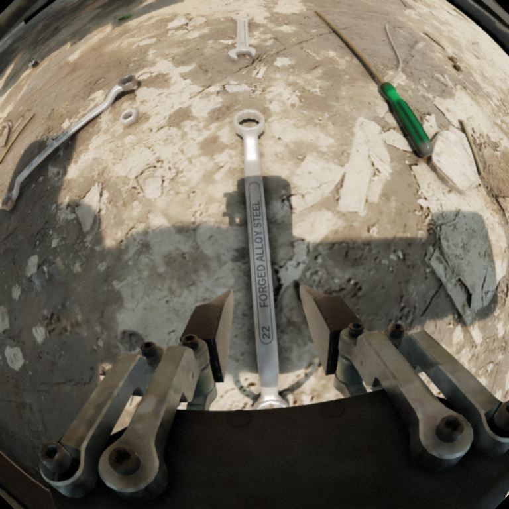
which way in the cam pic up or down so the jaws face the silver open end wrench at pixel (x=243, y=32)
Up.
What's the depth of the silver open end wrench at pixel (x=243, y=32) in this frame? A rough figure will do.
25 centimetres.
Give the fingertip-relative position of the green handled screwdriver, gripper frame. A rough figure will do.
Right by 17 centimetres, up by 13 centimetres, forward by 9 centimetres.
Can you confirm the jaws are lined up with the point at (x=285, y=299) to within 2 centimetres? Yes or no?
No.
What's the planar correction from the current tool axis to the point at (x=287, y=362)? A rough figure will do.
Right by 2 centimetres, down by 8 centimetres.
The silver ring wrench at pixel (x=264, y=340) closer than 10 centimetres to the fingertips? Yes or no?
Yes.
Is the point at (x=54, y=283) less than 50 centimetres from where the fingers end? Yes or no?
Yes.
If I wanted my jaws lined up with the silver open end wrench at pixel (x=243, y=32), how far would I slide sideways? A rough figure will do.
Left by 2 centimetres.
